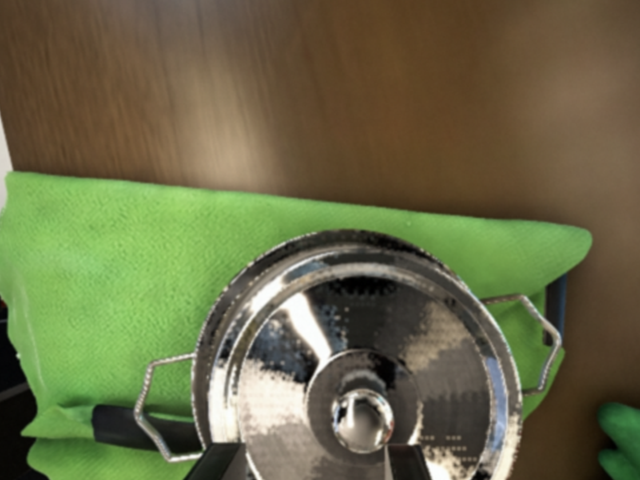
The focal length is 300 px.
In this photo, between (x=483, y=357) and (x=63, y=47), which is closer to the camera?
(x=483, y=357)

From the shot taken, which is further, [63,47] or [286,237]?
[63,47]

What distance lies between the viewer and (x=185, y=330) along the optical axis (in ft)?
0.43

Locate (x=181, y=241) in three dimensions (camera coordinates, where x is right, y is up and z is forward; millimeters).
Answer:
(-58, -1, 133)

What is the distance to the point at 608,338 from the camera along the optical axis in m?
0.12

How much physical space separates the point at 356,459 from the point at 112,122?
16.8 cm

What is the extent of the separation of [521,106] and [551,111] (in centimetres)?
1.3

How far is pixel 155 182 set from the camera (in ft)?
0.46

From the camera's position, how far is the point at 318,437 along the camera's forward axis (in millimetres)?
89

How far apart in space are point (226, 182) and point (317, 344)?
0.276 feet

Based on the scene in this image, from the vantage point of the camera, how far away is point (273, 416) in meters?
0.09

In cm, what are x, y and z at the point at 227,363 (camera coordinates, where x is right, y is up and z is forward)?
(-2.8, -3.9, 9.5)

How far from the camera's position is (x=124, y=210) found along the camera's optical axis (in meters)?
0.13

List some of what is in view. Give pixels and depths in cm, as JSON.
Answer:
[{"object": "pot", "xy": [303, 249], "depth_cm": 9.5}]

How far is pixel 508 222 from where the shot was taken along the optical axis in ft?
0.37

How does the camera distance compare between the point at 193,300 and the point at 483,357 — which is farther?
the point at 193,300

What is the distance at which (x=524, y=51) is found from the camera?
12.4 cm

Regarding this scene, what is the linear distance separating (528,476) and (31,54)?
0.29 m
